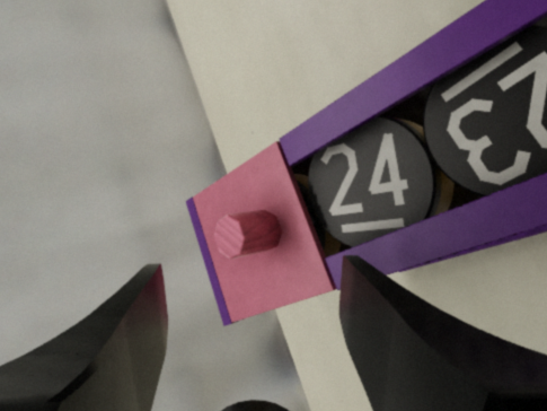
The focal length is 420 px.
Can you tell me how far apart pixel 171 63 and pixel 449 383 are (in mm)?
503

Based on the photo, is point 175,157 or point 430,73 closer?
point 430,73

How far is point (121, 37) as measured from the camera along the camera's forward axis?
487mm

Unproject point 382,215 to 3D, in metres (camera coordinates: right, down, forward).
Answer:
(0.038, 0.003, 0.153)

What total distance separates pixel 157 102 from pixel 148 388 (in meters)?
0.423

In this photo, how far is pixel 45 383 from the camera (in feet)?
0.190

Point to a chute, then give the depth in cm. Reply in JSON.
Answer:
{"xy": [271, 255], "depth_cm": 17.6}

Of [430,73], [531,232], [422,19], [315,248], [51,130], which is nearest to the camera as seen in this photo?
[430,73]

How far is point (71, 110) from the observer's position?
43.4 centimetres

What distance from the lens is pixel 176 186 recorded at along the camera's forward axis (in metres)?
0.460

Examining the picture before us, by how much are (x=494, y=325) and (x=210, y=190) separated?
158mm

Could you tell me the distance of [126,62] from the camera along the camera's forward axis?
479 millimetres

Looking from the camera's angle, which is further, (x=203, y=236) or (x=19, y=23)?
(x=19, y=23)

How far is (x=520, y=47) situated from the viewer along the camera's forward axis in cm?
12.3

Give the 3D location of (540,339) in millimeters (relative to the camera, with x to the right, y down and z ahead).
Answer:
(121, 60, 205)

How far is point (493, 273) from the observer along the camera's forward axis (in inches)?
8.56

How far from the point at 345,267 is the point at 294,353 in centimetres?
33.7

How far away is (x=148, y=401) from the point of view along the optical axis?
10.1 centimetres
